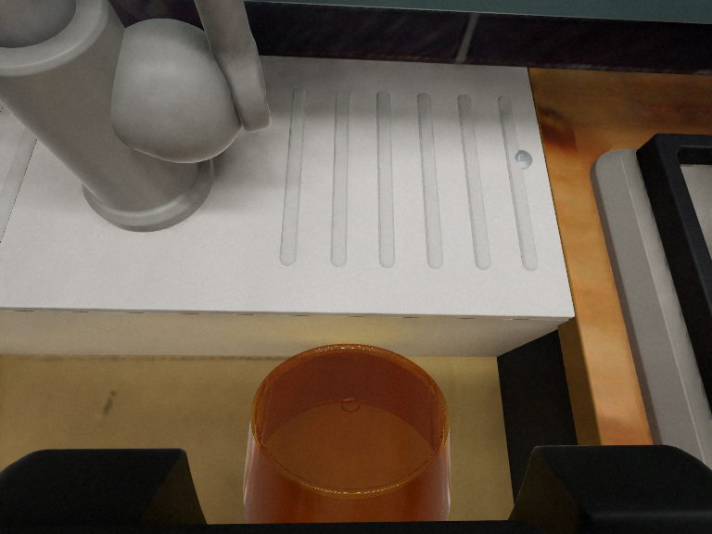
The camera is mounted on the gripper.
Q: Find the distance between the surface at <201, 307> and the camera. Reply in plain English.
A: From the lens, the surface at <201, 307> is about 14.5 centimeters away.
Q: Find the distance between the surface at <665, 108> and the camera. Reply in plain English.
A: From the lens, the surface at <665, 108> is about 19.0 centimeters away.
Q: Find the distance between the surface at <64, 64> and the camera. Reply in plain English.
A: From the lens, the surface at <64, 64> is about 9.3 centimeters away.
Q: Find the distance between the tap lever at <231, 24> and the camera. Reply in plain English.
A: From the lens, the tap lever at <231, 24> is about 10.0 centimeters away.
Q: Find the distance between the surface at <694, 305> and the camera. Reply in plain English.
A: From the lens, the surface at <694, 305> is about 13.4 centimeters away.
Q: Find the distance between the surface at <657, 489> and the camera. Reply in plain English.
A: From the lens, the surface at <657, 489> is about 4.2 centimeters away.
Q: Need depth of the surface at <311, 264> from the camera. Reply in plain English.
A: The surface at <311, 264> is at a depth of 15.3 centimeters.
